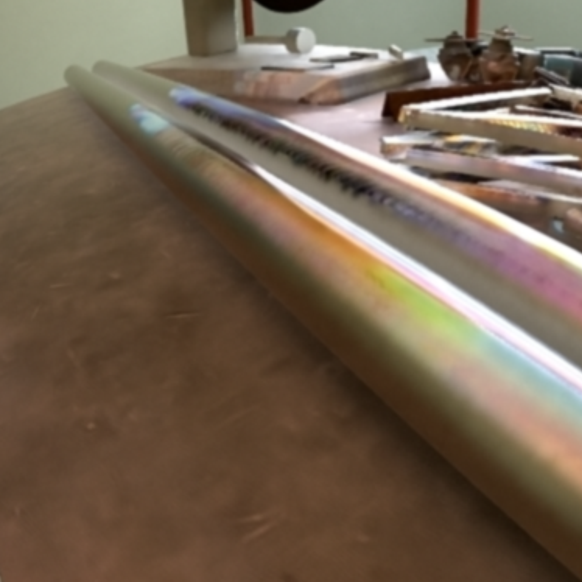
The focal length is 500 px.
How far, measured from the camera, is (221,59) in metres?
0.79

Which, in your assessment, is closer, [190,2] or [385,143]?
[385,143]

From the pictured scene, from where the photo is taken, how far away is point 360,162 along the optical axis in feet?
0.90

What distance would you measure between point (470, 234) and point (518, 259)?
0.088 feet

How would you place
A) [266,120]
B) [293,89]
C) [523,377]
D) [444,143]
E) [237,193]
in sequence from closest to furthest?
[523,377] < [237,193] < [444,143] < [266,120] < [293,89]

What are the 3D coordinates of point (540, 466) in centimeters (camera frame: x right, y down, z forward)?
(6.5, 4.6, 11.4)

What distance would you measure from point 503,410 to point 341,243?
0.10 meters

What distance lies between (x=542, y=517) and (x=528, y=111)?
1.522ft

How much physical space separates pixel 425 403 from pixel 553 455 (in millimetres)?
45

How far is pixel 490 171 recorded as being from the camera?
29.5cm

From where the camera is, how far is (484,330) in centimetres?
14.7

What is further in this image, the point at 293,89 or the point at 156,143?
the point at 293,89

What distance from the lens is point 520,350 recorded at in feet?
0.45

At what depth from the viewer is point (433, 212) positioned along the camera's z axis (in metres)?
0.22

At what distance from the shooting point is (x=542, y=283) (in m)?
0.17

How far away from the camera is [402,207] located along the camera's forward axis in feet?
0.77

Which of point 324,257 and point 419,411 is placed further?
point 324,257

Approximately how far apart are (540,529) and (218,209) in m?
0.22

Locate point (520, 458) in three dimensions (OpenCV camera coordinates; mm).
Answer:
(61, 45, 119)

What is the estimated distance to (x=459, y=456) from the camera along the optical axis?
13.9 cm

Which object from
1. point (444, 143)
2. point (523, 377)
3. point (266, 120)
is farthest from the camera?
point (266, 120)

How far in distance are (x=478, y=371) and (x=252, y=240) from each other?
133mm

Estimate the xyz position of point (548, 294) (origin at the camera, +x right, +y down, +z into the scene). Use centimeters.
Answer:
(9.6, 0.1, 17.0)
